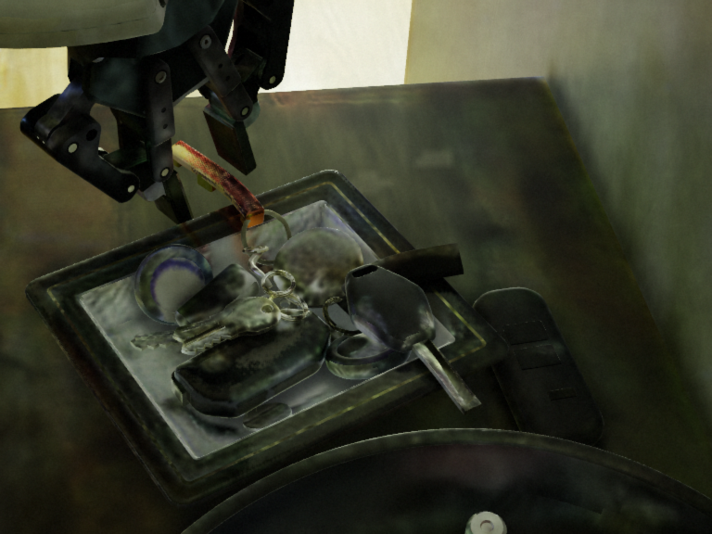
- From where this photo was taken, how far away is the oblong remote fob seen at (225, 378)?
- 0.600 m
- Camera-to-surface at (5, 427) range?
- 0.600 m
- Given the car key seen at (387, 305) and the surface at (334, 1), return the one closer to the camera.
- The car key seen at (387, 305)
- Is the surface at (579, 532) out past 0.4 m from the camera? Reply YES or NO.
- YES
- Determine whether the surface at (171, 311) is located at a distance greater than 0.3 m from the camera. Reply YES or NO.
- YES
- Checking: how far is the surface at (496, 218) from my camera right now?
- 0.716 m
